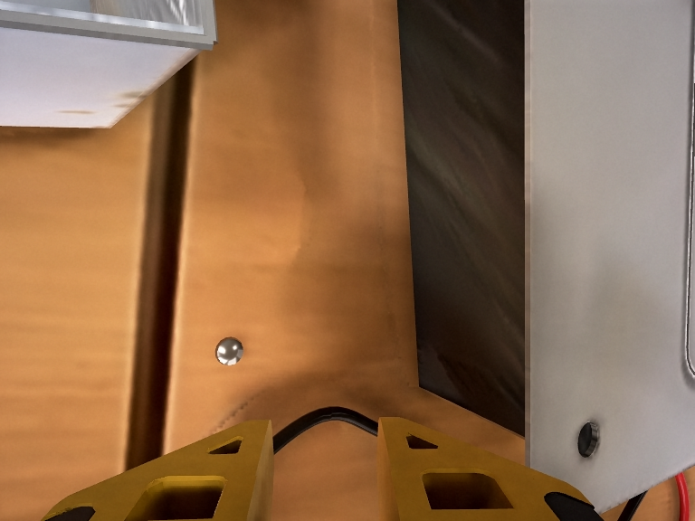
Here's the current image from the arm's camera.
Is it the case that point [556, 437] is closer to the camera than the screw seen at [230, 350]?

Yep.

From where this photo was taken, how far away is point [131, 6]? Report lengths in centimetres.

7.0 cm.

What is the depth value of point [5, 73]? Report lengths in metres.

0.057 m.

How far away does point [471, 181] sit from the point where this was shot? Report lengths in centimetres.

13.6 cm.

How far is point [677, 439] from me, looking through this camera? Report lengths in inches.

5.2 in.

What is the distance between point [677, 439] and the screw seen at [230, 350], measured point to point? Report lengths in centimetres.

12.3 cm.

